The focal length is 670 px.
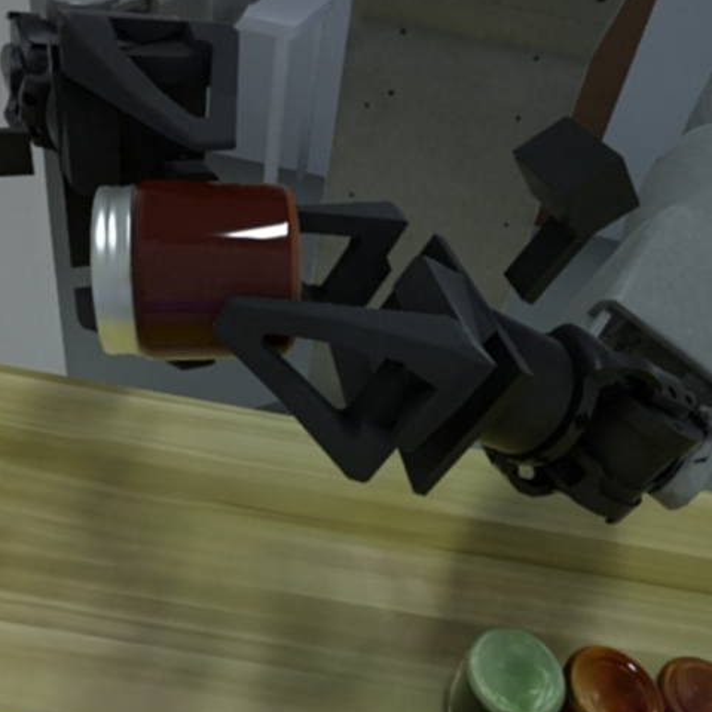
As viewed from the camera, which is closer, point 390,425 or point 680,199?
point 390,425

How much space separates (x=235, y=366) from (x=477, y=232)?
1.408m

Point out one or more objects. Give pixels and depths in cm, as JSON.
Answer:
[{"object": "green candle jar", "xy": [503, 691], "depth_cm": 40.3}]

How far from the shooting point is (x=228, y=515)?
556 millimetres

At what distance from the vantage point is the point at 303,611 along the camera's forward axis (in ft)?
1.628

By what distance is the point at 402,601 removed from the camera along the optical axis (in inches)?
20.29

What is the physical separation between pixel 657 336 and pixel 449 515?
0.974 feet

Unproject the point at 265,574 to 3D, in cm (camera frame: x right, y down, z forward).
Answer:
(-7.0, 16.8, 51.6)

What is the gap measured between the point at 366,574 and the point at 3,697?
25.6cm

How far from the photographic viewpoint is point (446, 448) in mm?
250

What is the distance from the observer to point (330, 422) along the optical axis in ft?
0.762

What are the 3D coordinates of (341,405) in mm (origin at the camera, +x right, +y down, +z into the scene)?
(-16, 52, 713)

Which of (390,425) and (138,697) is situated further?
(138,697)

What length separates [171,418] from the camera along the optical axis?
2.086 ft

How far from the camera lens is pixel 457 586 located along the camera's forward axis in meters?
0.533

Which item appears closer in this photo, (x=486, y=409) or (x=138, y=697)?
(x=486, y=409)

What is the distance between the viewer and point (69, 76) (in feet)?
0.807

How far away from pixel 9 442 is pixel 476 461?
42.4 centimetres
